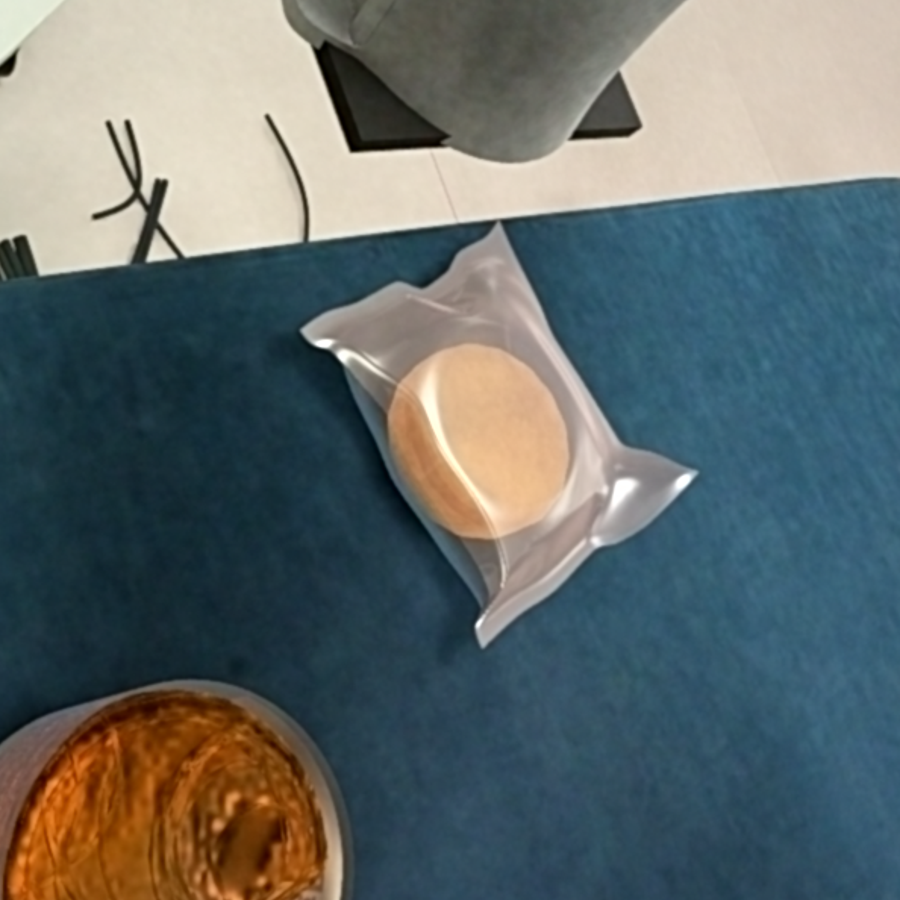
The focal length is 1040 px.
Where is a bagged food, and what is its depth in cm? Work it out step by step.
Location: (431, 382)
Endpoints: (386, 287), (587, 556)
Size in pixels = √((587 - 386)² + (556 - 287)²) = 336 px
Real size ≈ 12.3 cm
Depth = focal length × real size / size in pixels = 1040 × 12.3 / 336 = 38.1 cm
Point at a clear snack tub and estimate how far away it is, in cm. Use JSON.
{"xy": [156, 793], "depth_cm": 23.0}
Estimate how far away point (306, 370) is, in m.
0.37
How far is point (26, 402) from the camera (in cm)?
31.4
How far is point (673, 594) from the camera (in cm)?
42.3
